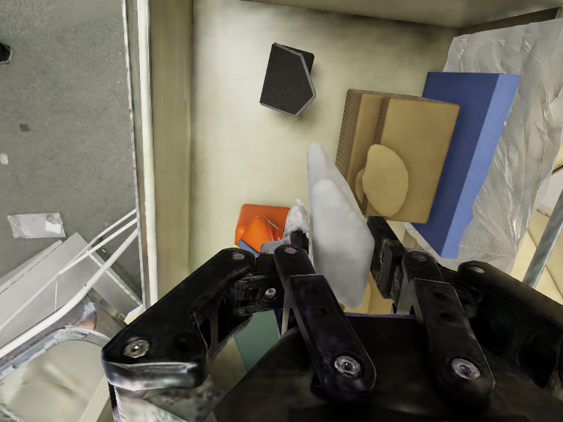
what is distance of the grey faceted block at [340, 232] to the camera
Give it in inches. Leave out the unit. 5.6
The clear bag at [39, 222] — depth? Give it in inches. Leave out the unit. 64.5
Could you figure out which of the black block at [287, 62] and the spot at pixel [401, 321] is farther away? black block at [287, 62]
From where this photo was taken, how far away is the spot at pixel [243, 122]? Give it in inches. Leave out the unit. 17.8
